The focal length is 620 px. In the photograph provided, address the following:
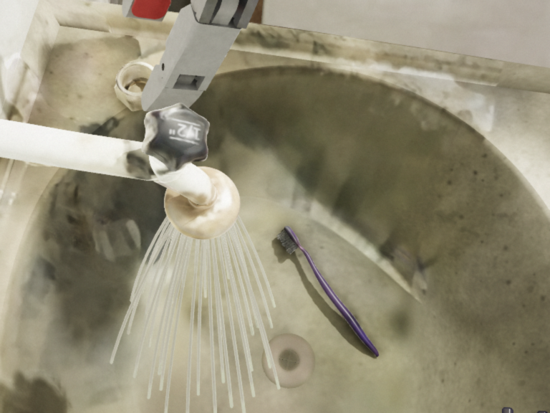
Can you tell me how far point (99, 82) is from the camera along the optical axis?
587mm

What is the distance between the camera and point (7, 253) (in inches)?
20.26

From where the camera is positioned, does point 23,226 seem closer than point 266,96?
Yes

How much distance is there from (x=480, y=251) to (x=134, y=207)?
0.37 meters

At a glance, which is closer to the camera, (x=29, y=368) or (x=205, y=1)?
(x=205, y=1)

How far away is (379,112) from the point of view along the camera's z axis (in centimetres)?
64.2

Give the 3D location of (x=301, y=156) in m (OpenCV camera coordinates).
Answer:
(0.031, -0.057, 0.704)

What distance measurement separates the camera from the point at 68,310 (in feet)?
1.93

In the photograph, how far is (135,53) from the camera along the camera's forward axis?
23.76 inches

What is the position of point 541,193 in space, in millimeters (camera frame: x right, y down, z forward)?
(246, -12, 571)

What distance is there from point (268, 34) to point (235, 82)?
5.7 cm

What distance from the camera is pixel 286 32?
607 mm

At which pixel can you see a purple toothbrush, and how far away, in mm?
(287,241), 740 mm

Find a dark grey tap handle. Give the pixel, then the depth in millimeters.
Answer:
(186, 141), 278 millimeters

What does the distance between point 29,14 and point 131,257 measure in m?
0.26

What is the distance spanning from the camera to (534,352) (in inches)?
23.04

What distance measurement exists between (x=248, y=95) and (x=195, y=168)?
1.048 ft

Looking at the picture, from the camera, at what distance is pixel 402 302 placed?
72.6 centimetres

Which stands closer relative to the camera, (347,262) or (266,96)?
(266,96)
